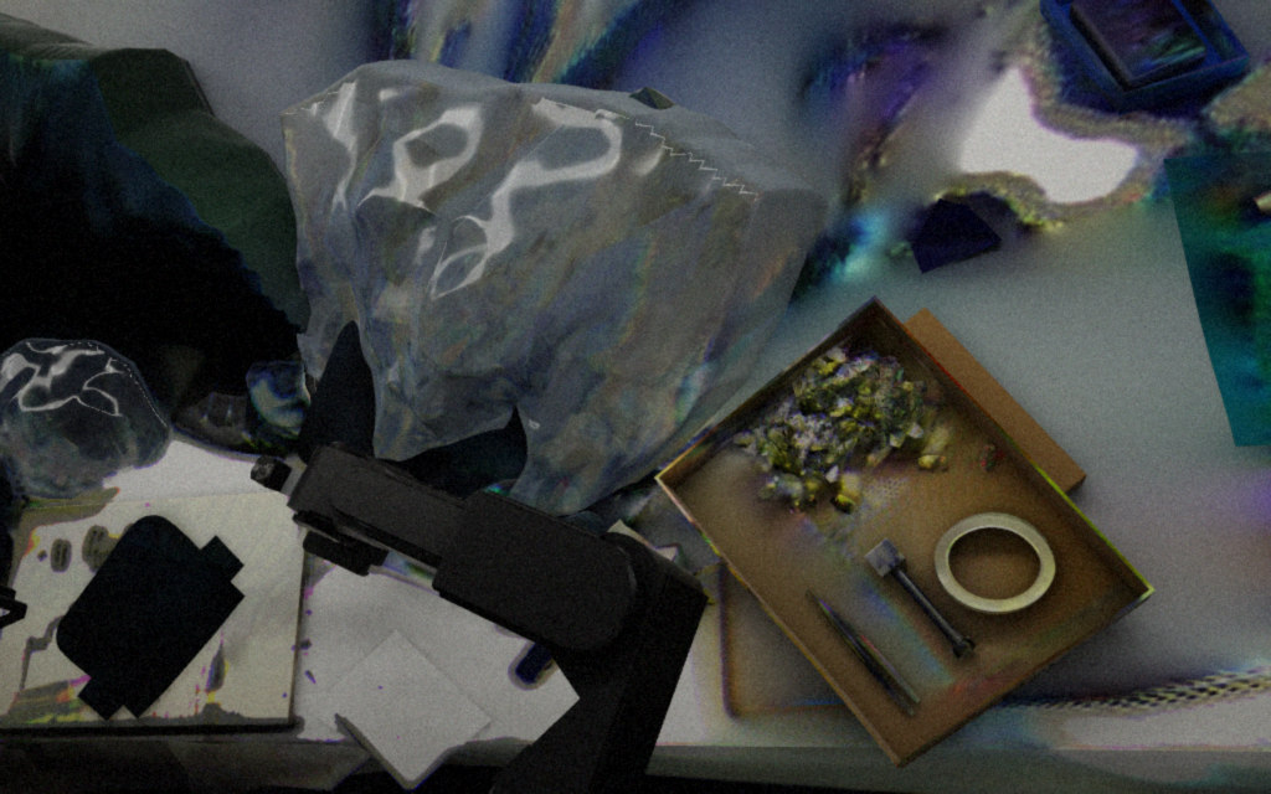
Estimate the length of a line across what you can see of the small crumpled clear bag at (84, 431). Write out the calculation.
True size ≈ 16.8 cm
Edges: (84, 339), (84, 490)
Size in the image = 490 - 339 = 151 px
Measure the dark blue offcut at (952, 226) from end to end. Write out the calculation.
True size ≈ 6.9 cm
Edges: (913, 243), (979, 216)
Size in the image = √((979 - 913)² + (243 - 216)²) = 71 px
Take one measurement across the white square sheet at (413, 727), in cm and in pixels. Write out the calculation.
True size ≈ 12.9 cm
Edges: (353, 670), (446, 759)
Size in the image = √((446 - 353)² + (759 - 670)²) = 129 px
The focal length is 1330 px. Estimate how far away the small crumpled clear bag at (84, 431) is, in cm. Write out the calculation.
Distance = focal length · true size / size in the image = 1330 · 16.8 / 151 = 148.0 cm
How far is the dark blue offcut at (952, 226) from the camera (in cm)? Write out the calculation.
Distance = focal length · true size / size in the image = 1330 · 6.9 / 71 = 129.3 cm
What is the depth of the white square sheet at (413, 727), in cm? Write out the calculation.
Distance = focal length · true size / size in the image = 1330 · 12.9 / 129 = 133.0 cm
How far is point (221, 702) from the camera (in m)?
1.290
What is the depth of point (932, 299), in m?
1.316
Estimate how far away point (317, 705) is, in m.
1.279
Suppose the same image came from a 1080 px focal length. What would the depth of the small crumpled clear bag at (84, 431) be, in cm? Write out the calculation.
Distance = focal length · true size / size in the image = 1080 · 16.8 / 151 = 120.2 cm
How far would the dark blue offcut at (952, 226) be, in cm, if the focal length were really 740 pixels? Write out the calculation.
Distance = focal length · true size / size in the image = 740 · 6.9 / 71 = 71.9 cm
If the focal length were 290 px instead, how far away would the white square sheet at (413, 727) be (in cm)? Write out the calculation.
Distance = focal length · true size / size in the image = 290 · 12.9 / 129 = 29.0 cm
